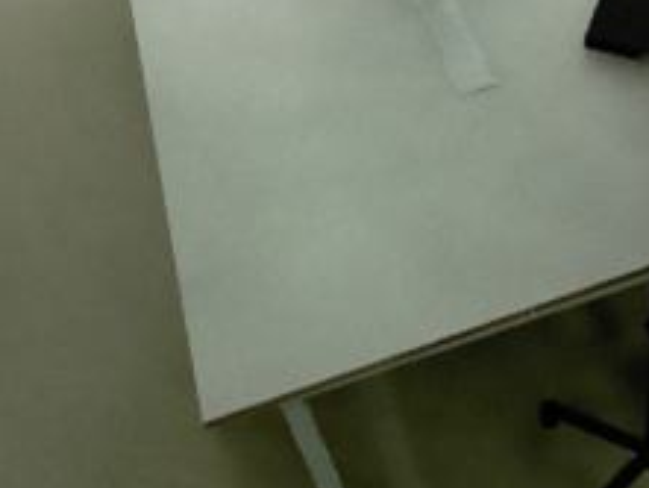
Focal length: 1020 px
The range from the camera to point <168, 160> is 6.2 ft.
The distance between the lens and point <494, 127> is 6.0 ft.
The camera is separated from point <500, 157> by 5.8 ft.
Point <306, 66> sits 6.4 ft from the camera.
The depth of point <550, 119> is 5.9 ft.
